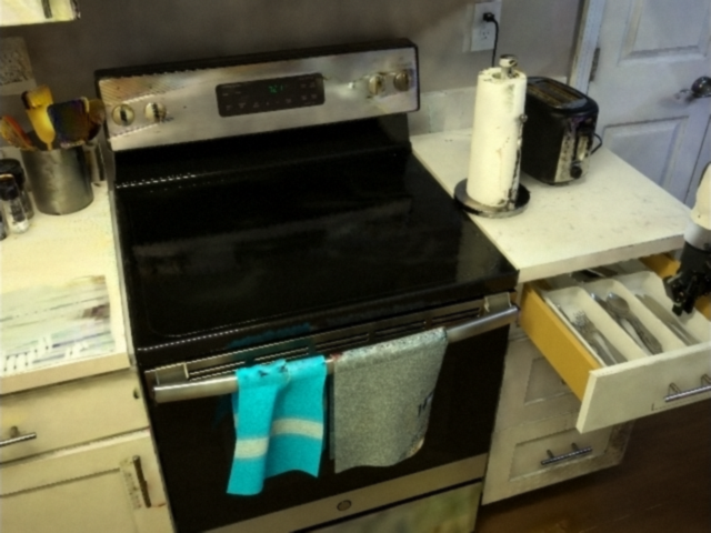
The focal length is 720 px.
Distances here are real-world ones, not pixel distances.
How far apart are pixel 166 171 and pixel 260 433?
2.335 ft

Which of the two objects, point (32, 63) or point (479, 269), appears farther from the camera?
point (32, 63)

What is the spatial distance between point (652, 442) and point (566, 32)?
4.192ft

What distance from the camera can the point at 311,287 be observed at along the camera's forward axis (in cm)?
139.9

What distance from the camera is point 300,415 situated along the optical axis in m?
1.373

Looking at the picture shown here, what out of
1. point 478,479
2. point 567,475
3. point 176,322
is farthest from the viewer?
point 567,475

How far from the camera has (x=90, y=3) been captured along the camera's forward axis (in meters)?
1.530

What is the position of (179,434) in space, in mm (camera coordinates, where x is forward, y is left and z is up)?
(1400, 343, -327)

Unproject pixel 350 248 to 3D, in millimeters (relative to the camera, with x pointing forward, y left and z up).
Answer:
(1508, 10, 38)

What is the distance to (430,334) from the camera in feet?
4.546

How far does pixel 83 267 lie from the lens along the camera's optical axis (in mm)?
1444

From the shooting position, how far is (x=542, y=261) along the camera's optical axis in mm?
1468

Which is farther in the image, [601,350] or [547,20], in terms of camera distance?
[547,20]

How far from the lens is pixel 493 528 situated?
2.005 meters

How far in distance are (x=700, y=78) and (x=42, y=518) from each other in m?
2.091

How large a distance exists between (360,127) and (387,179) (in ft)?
0.550

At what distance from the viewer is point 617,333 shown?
149.1 centimetres

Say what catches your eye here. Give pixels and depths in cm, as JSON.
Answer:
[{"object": "paper towel holder", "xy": [523, 193], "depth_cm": 165.8}, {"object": "pale patterned sheet", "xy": [59, 312], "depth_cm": 132.1}, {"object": "drawer", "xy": [609, 396], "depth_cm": 133.2}, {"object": "speckled towel", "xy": [386, 431], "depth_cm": 147.2}, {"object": "yellow spatula", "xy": [39, 117], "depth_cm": 145.8}]
